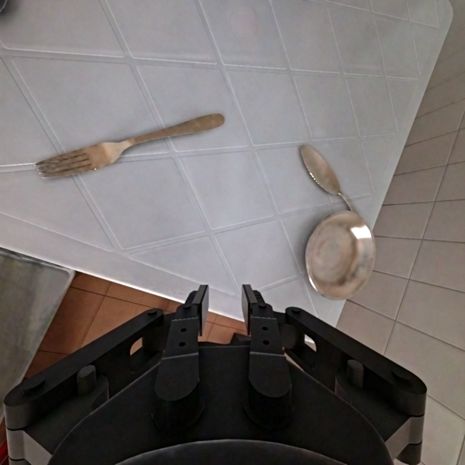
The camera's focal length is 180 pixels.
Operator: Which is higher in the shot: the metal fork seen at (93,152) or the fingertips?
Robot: The metal fork seen at (93,152)
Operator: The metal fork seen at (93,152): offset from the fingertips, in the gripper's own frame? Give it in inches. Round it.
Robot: 6 inches left, 5 inches up, 3 inches forward
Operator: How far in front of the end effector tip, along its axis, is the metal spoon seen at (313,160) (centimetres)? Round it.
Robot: 16 centimetres
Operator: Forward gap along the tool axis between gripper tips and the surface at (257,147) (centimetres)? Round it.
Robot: 13 centimetres
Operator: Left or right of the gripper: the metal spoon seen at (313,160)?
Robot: Right
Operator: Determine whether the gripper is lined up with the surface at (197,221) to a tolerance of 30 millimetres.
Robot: Nope
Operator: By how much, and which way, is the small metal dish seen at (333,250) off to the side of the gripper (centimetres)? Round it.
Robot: 20 centimetres right
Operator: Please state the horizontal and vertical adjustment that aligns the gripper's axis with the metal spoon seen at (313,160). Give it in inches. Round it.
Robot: 6 inches right, 6 inches up
